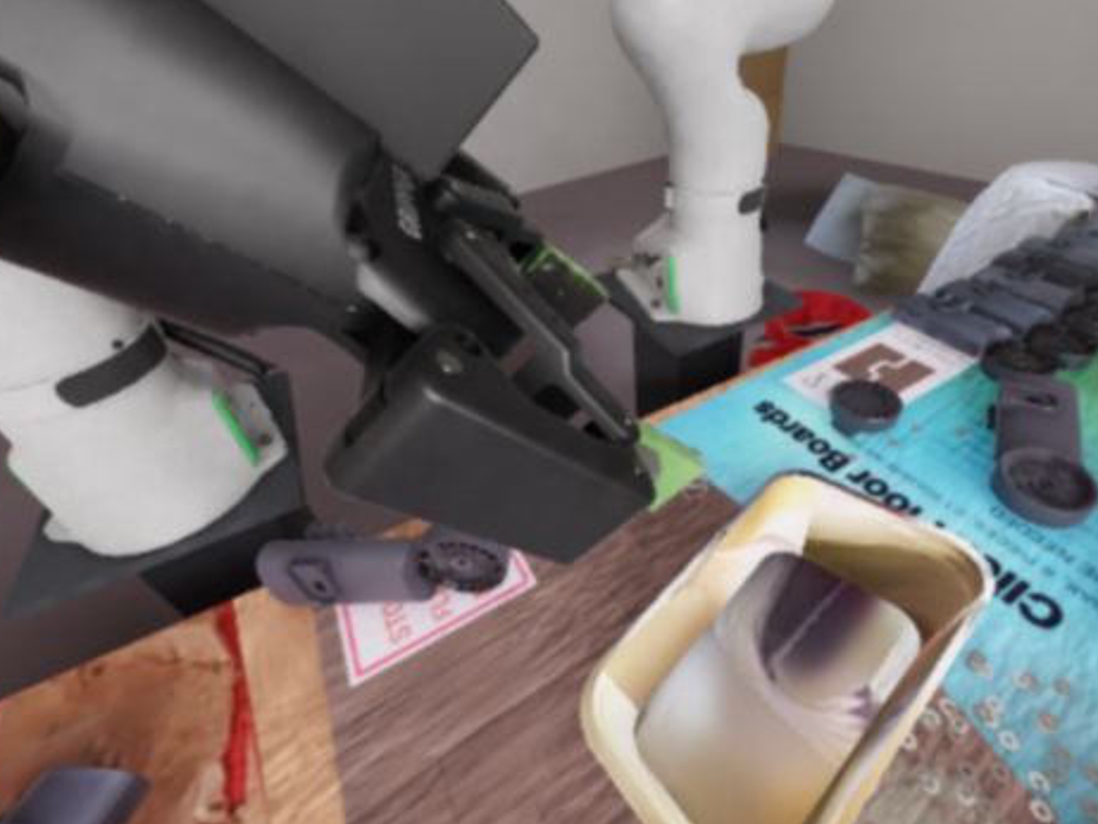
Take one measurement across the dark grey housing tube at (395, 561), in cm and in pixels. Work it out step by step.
Physical size ≈ 16.6 cm
Opposite edges: (257, 566), (509, 557)
Apparent size = √((509 − 257)² + (566 − 557)²) = 252 px
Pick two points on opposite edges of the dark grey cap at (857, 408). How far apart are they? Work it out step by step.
Physical size ≈ 6.4 cm
Opposite edges: (829, 408), (902, 408)
Apparent size = 902 − 829 = 73 px
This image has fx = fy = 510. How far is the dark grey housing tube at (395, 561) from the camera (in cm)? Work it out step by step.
Depth = focal length × physical size ÷ apparent size = 510 × 16.6 ÷ 252 = 33.6 cm
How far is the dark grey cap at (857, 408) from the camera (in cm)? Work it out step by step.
Depth = focal length × physical size ÷ apparent size = 510 × 6.4 ÷ 73 = 44.7 cm
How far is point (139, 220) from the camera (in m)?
0.076
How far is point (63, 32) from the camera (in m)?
0.063
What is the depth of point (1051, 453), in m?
0.405
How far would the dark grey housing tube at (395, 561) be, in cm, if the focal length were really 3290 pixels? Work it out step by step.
Depth = focal length × physical size ÷ apparent size = 3290 × 16.6 ÷ 252 = 216.7 cm
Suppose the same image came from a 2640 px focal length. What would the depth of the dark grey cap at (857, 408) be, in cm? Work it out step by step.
Depth = focal length × physical size ÷ apparent size = 2640 × 6.4 ÷ 73 = 231.5 cm
